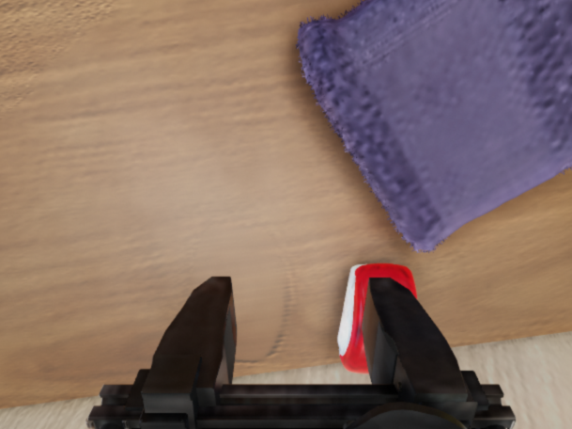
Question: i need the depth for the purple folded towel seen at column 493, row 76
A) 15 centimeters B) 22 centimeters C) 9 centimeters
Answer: A

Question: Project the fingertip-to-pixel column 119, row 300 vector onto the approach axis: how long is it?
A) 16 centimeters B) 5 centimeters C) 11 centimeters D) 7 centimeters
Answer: B

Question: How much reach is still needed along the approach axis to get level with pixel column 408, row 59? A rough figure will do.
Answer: 4 centimeters

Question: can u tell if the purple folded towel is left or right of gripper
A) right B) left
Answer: A

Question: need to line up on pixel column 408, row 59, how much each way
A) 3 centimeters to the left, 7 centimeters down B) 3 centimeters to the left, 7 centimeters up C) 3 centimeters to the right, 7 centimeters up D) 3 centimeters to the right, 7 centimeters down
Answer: C

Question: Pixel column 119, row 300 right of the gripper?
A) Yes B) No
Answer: B

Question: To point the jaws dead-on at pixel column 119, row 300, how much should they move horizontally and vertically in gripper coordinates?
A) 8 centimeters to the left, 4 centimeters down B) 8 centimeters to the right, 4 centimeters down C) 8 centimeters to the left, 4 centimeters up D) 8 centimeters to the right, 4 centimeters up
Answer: A

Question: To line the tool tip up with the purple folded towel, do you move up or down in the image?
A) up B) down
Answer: A

